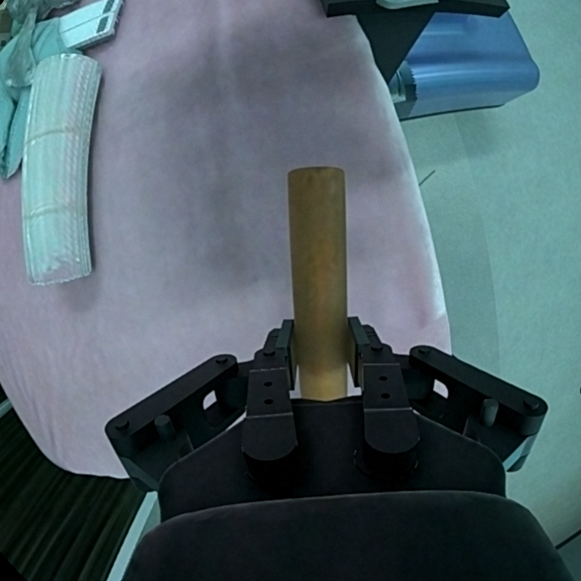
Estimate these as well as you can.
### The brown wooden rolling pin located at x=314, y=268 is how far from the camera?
0.126 metres

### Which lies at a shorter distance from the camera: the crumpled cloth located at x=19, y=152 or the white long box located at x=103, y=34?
the white long box

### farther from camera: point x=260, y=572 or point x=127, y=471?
point x=127, y=471

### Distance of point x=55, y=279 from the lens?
0.211 metres

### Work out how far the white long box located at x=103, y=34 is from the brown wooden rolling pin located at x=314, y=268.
0.344 metres

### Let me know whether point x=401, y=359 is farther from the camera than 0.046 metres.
yes

